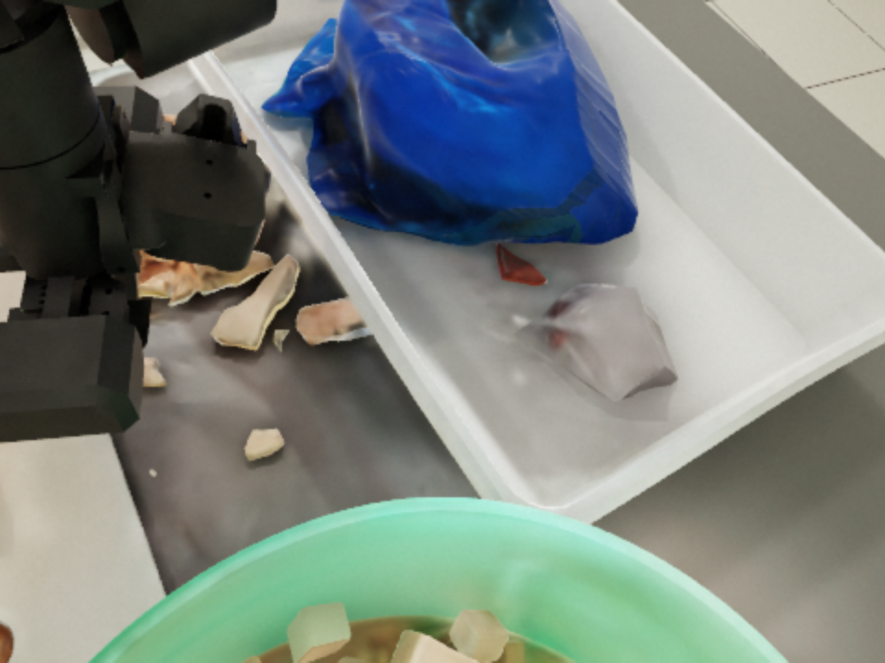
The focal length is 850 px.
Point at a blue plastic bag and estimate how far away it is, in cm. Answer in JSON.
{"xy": [397, 89], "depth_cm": 49.4}
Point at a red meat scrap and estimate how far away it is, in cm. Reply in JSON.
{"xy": [524, 269], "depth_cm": 55.2}
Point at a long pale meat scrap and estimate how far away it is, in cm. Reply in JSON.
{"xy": [253, 321], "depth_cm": 49.0}
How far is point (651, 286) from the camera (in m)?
0.575
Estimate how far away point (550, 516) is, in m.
0.302
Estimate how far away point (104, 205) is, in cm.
33.2
